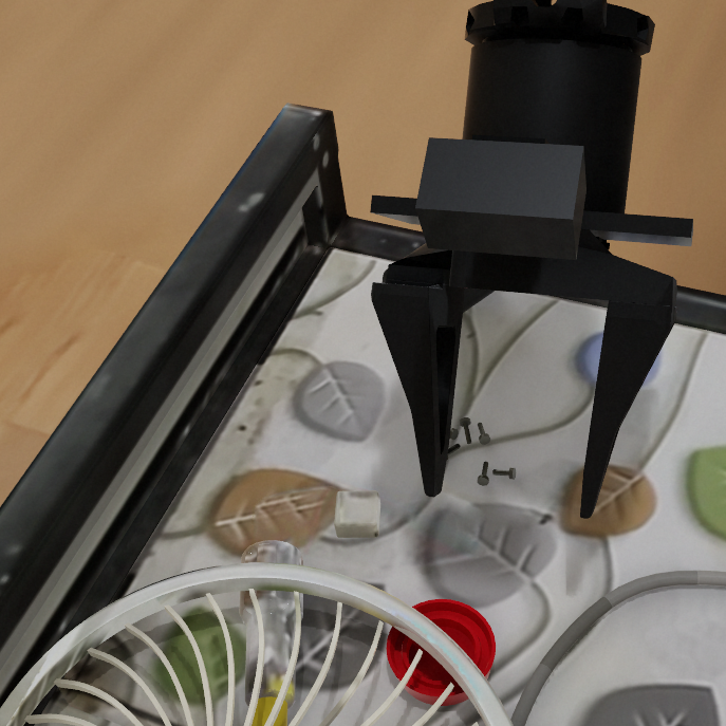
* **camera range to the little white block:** 20 in
